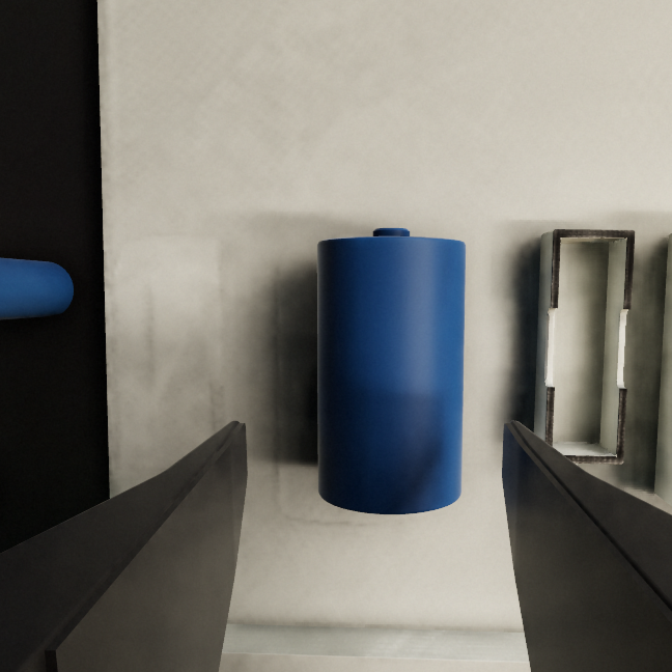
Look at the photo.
> If you want to line up with the spot at pixel (567, 20), is it a left or a right move? Return JSON.
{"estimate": "right"}
> Measure how far the large blue cylinder @ (368, 463) is from the gripper's fingertips. In cm, please. Return JSON.
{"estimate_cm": 1.1}
> How close are the fingertips to the spot at pixel (212, 141), distance-wise in cm? Return JSON.
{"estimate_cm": 9.1}
> Which way to the spot at pixel (324, 536) from the tool tip, left or right? Return JSON.
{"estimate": "left"}
> How far back from the lens is the spot at pixel (324, 536) in cm? Return JSON.
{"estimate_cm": 17.4}
> What's the approach-axis offset to the spot at pixel (567, 20) from the fingertips in cm? Return JSON.
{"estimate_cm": 5.0}
